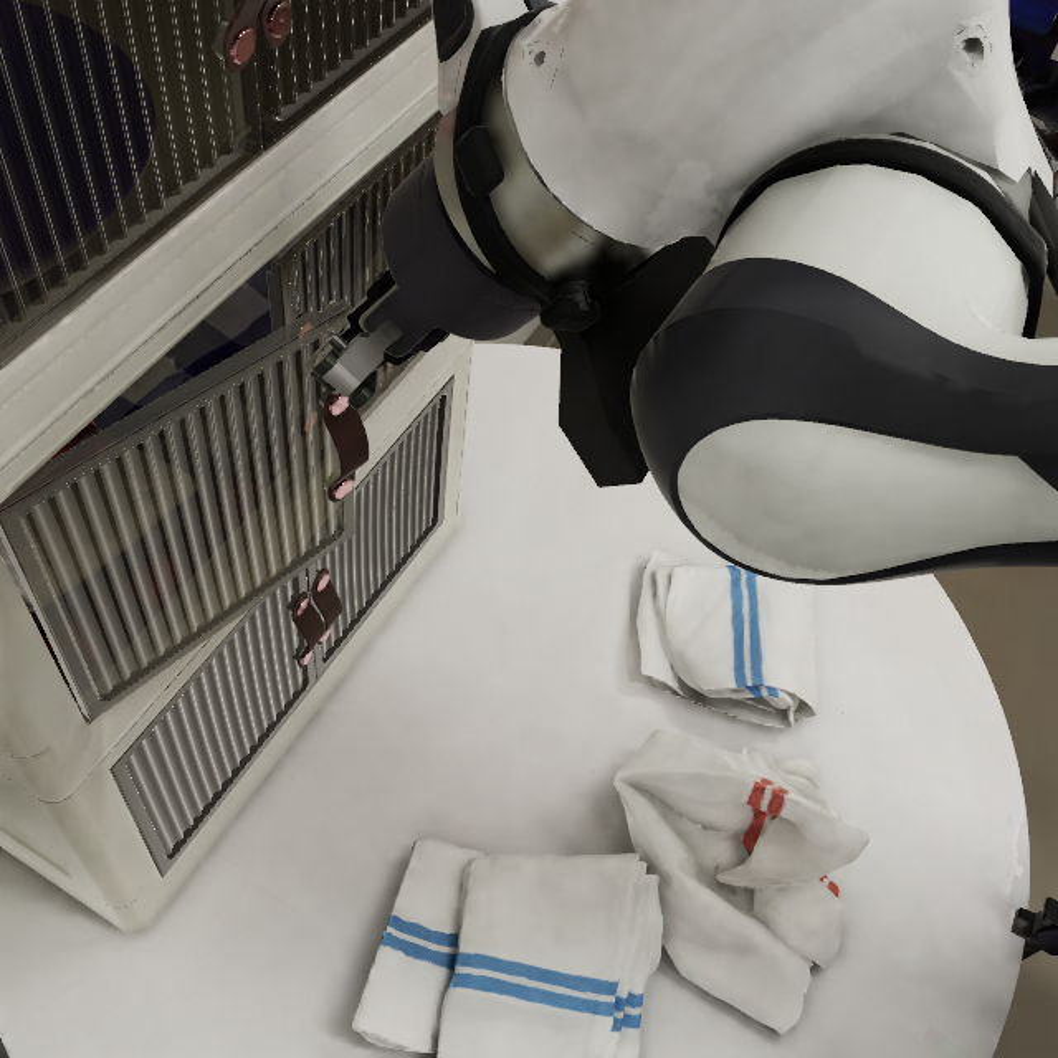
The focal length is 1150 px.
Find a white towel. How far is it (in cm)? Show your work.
Location: (774, 900)
Edges: (618, 793), (841, 923)
Apparent size = √((841 - 618)² + (923 - 793)²) = 258 px
Real size ≈ 20.0 cm
Depth = focal length · real size / apparent size = 1150 · 20.0 / 258 = 89.1 cm
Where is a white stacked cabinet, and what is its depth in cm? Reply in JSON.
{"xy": [238, 685], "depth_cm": 83.2}
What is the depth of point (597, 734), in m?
1.01
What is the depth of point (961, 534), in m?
0.30
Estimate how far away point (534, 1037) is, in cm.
84.1
